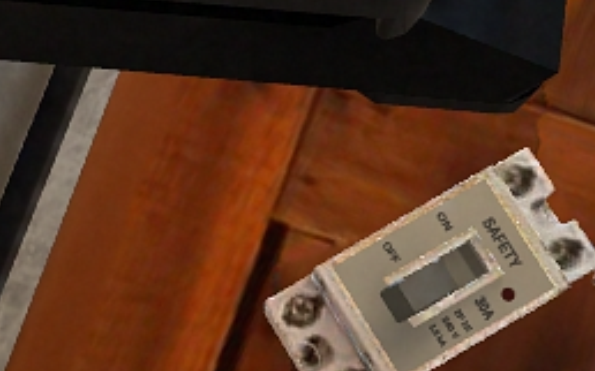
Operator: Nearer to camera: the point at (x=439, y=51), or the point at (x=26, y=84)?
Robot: Out of the point at (x=439, y=51) and the point at (x=26, y=84), closest to the camera is the point at (x=439, y=51).
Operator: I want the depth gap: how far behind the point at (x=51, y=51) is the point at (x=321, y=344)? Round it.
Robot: Along the optical axis, the point at (x=321, y=344) lies beyond the point at (x=51, y=51) by 16 cm.
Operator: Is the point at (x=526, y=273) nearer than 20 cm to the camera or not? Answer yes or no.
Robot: No.
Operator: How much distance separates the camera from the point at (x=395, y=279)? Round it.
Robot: The point at (x=395, y=279) is at a depth of 28 cm.
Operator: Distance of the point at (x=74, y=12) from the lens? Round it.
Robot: The camera sees the point at (x=74, y=12) at a depth of 13 cm.
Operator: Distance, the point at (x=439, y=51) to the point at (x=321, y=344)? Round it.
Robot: Measured in 3D, the distance from the point at (x=439, y=51) to the point at (x=321, y=344) is 17 cm.
